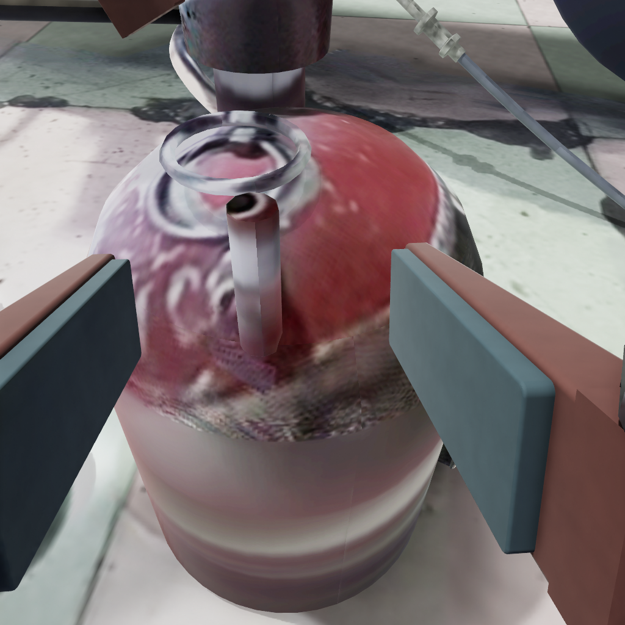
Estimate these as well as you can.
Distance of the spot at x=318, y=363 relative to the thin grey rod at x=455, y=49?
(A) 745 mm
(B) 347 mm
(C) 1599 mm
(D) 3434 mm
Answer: B
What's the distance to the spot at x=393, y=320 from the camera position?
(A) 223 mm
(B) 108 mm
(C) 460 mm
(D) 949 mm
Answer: B
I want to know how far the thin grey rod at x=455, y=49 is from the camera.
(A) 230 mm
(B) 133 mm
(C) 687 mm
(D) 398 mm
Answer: D
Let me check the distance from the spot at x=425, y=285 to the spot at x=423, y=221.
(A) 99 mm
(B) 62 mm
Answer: B
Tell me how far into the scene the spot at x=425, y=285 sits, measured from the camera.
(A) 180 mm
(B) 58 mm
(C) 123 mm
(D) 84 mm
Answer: D
